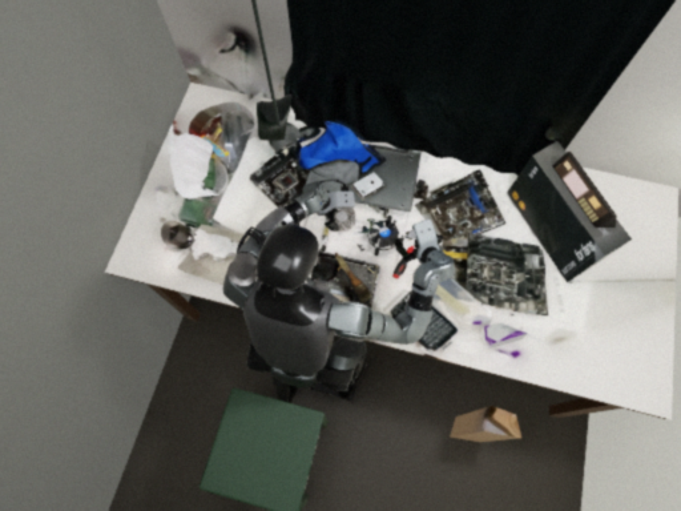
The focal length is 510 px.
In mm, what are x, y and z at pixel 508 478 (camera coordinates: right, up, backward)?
(665, -880, -2004)

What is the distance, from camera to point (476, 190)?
5.302 ft

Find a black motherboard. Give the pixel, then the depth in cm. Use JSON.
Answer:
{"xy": [454, 209], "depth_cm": 159.1}

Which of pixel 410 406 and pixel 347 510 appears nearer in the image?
pixel 347 510

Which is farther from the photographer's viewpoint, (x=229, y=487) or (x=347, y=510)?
(x=347, y=510)

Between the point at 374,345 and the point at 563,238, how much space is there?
0.998 m

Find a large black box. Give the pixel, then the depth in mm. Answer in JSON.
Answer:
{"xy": [563, 238], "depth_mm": 1441}

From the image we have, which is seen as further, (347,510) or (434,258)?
(347,510)

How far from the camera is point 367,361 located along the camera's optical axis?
2172mm

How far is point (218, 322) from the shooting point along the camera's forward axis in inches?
88.06

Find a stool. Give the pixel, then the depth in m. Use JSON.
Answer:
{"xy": [248, 435], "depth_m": 1.633}

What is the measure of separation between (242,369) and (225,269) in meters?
0.785

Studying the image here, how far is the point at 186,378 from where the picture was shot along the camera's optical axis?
2.151 meters

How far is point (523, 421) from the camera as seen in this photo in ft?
6.825

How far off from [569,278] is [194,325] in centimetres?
152.9

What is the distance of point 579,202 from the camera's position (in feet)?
4.415

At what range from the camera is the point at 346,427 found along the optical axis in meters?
2.076

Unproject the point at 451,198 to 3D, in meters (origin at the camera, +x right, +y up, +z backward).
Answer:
(0.353, 0.180, -1.614)

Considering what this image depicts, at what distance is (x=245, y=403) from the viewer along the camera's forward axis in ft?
5.473

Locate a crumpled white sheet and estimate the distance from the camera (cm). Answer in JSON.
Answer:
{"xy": [221, 245], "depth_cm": 150.7}

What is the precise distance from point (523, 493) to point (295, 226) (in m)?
1.588
